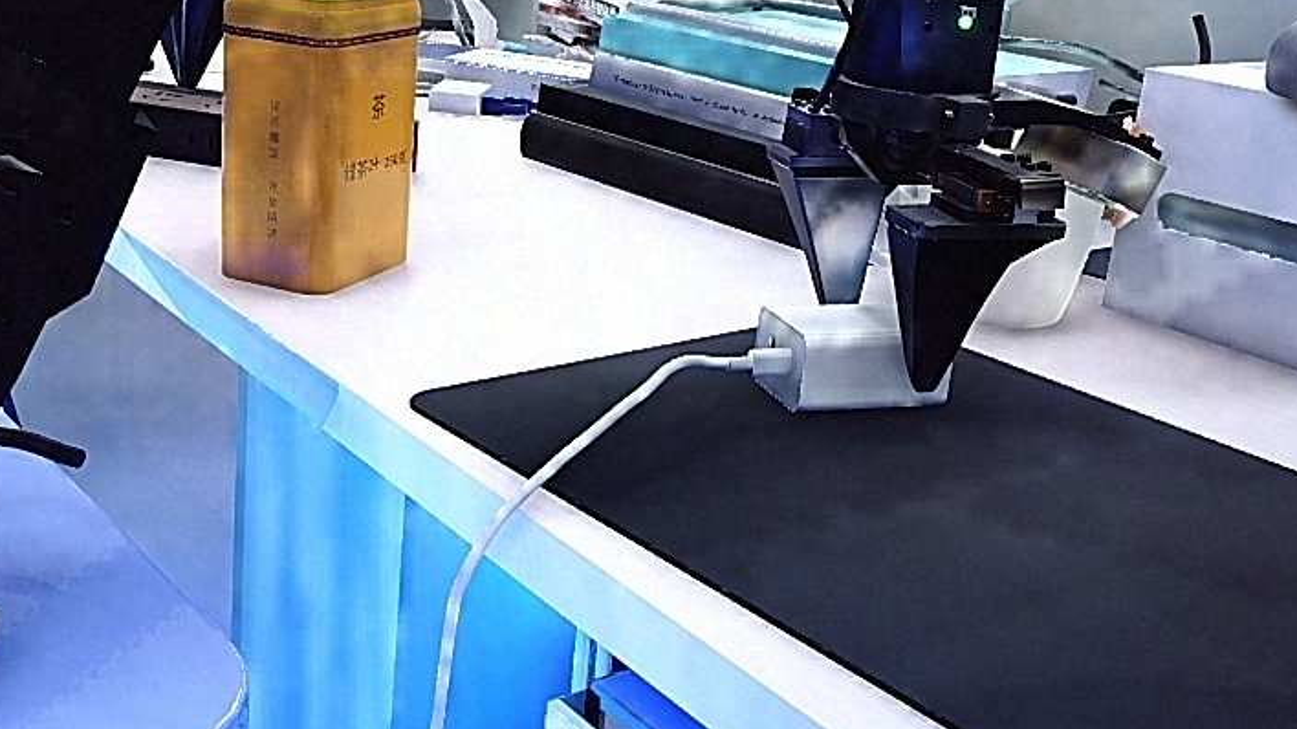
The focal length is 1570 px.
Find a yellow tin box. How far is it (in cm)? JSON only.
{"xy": [310, 202], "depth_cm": 68.7}
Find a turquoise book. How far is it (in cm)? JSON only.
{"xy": [689, 48], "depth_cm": 95.8}
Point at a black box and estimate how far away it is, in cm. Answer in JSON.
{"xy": [640, 165], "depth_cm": 93.6}
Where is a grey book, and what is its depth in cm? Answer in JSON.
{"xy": [664, 92], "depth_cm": 96.7}
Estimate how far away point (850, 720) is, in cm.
40.1
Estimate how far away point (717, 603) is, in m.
0.456
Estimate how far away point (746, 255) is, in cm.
83.4
